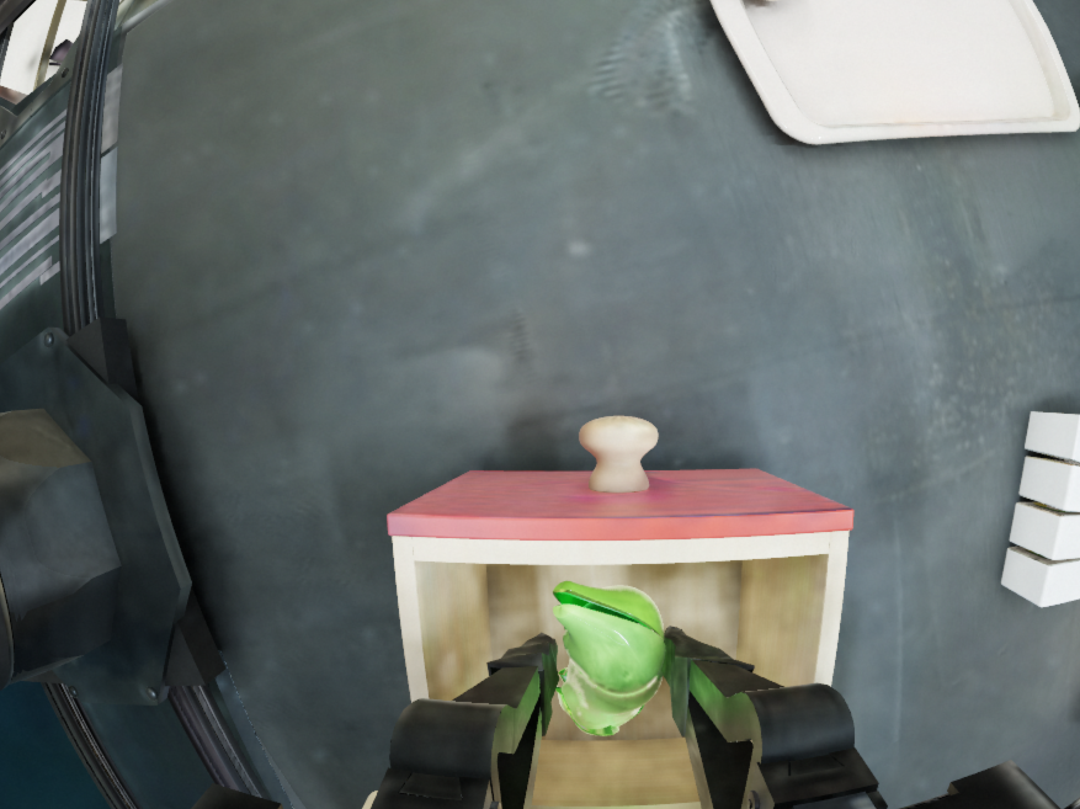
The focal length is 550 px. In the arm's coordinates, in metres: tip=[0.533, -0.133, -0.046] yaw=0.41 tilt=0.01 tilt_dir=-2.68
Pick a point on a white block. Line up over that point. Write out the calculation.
White block: pixel (1033, 519)
Going straight down, the gripper lands at: (609, 641)
Error right in the picture ≈ 0.208 m
Error up in the picture ≈ 0.021 m
Picture right, in the arm's axes = (cos(yaw), sin(yaw)) = (cos(0.41), sin(0.41)) = (0.917, 0.399)
Picture up, in the arm's axes = (-sin(yaw), cos(yaw)) = (-0.399, 0.917)
Move = error right · picture right + error up · picture up = 0.208 · (0.917, 0.399) + 0.021 · (-0.399, 0.917) = (0.182, 0.102) m
Target = tip + move = (0.533, -0.133) + (0.182, 0.102) = (0.715, -0.031) m
Length of the move = √(0.182² + 0.102²) = 0.209 m
Lined up before moving (within 0.02 m)? 0.209 ≥ 0.02, so no
